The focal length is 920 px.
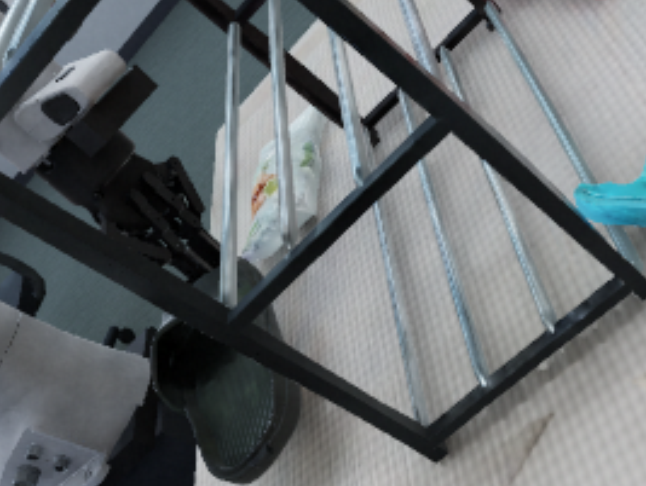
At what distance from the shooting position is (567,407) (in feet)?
1.722

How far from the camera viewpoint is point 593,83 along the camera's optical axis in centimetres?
68.0

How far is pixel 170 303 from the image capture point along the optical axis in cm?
49.9

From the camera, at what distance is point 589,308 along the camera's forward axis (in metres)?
0.523

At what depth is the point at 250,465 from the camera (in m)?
0.648

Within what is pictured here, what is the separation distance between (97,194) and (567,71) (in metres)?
0.403

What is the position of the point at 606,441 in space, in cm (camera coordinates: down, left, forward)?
(11.0, -15.7, 48.8)

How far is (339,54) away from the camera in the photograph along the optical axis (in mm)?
591

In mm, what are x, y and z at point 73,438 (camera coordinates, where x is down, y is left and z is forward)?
(198, 245, 958)

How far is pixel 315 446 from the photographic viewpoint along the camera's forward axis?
71.8 cm

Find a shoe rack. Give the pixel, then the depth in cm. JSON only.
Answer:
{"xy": [6, 199], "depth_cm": 45.8}

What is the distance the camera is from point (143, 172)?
0.853 metres
